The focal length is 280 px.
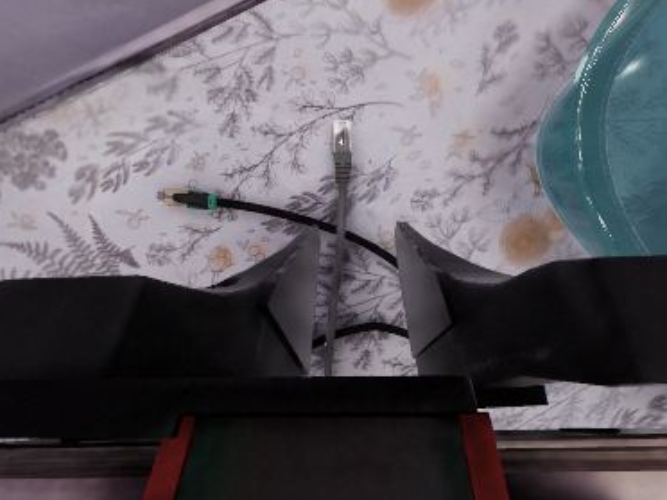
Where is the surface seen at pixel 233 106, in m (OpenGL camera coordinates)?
(-0.068, 0.101, -0.202)

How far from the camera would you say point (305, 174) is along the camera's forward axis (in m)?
0.205

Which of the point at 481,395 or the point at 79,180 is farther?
the point at 79,180

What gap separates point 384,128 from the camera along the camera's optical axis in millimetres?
200

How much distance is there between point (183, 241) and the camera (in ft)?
0.700

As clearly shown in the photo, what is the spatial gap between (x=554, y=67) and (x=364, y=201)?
6.70 inches

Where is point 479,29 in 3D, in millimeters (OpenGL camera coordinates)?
(106, 157, -190)

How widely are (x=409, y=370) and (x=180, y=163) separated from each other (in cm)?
23.3

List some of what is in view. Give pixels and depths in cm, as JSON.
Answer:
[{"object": "grey plug", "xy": [345, 147], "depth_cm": 19.3}, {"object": "ethernet plug", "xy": [198, 203], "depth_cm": 19.9}, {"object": "outer black ethernet cable", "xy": [232, 205], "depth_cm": 20.2}, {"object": "grey ethernet cable", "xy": [341, 223], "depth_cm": 19.6}]

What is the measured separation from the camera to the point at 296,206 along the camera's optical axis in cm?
20.8

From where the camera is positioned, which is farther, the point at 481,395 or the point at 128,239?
the point at 128,239

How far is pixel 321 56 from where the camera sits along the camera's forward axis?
0.643 ft

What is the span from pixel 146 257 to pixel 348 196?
0.156 m

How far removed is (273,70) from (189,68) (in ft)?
0.188

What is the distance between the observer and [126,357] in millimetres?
33

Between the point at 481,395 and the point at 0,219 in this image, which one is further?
the point at 0,219

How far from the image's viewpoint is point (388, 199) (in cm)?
20.5

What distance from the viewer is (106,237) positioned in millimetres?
215
